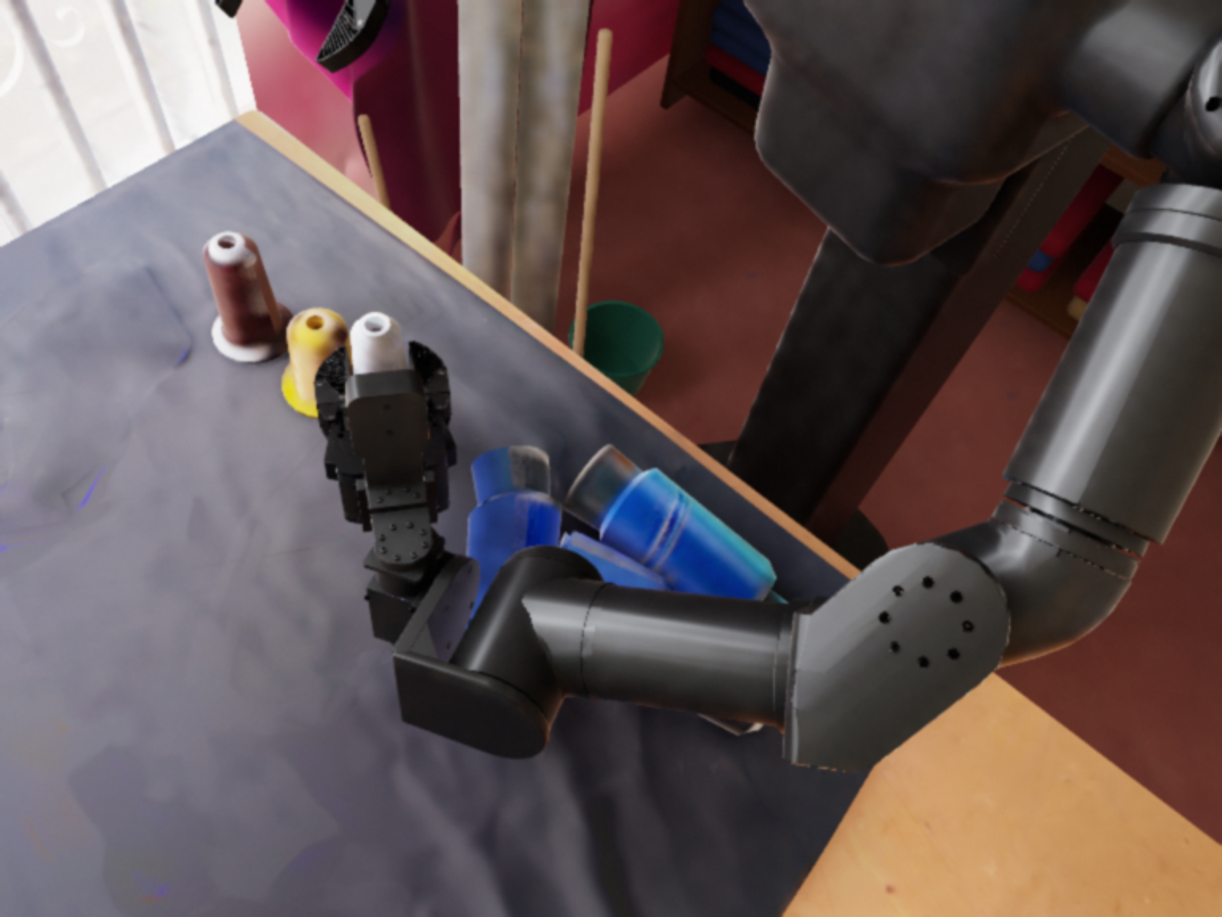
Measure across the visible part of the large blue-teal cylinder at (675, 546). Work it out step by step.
True size ~ 7.0 cm
Opposite edges: (654, 572), (706, 509)
Size in the image = sqrt((706 - 654)**2 + (572 - 509)**2) = 82 px
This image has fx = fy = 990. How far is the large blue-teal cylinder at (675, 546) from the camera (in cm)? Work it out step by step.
Distance = focal length * true size / size in the image = 990 * 7.0 / 82 = 84.5 cm
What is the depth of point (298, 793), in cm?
74.4
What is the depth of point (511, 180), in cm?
164.3
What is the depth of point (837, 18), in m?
0.618
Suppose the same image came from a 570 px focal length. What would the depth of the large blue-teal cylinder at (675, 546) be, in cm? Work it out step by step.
Distance = focal length * true size / size in the image = 570 * 7.0 / 82 = 48.7 cm
